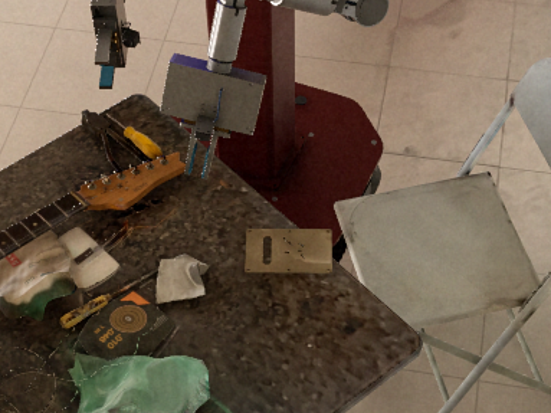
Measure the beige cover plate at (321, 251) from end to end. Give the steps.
Actual size ≈ 13.9 cm
Endpoints: (246, 251), (332, 251)
Apparent size = 332 - 246 = 86 px
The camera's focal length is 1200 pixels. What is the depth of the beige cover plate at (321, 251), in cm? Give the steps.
Distance = focal length * actual size / apparent size = 1200 * 13.9 / 86 = 194.0 cm
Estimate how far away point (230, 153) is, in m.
2.589
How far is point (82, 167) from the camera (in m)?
2.051
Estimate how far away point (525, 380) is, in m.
2.508
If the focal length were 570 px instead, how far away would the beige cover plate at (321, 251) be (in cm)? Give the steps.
Distance = focal length * actual size / apparent size = 570 * 13.9 / 86 = 92.1 cm
